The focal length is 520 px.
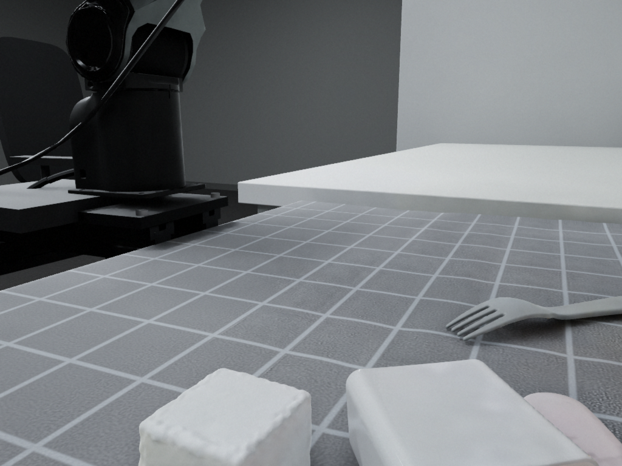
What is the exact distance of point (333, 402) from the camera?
0.191m

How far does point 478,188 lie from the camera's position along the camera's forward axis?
0.650 metres

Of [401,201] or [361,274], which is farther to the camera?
[401,201]

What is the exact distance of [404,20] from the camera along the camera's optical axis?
5.786ft

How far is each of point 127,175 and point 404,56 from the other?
5.046 feet

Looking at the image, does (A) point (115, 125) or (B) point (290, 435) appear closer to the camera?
(B) point (290, 435)

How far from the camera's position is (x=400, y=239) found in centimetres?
44.4

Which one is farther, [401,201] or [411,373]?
[401,201]

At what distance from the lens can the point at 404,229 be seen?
48.2 cm

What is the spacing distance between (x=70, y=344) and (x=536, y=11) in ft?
5.691

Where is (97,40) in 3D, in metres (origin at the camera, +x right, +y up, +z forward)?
(-0.165, 0.149, 0.403)

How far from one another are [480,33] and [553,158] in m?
0.707

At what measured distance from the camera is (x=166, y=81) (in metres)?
0.448

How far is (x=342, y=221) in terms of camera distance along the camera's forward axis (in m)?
0.517

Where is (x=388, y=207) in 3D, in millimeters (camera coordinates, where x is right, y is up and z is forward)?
(92, 30, 618)

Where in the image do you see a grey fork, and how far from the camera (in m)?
(509,314), 0.246 m

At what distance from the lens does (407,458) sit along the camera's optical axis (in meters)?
0.114

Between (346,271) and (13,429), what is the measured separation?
0.220 meters
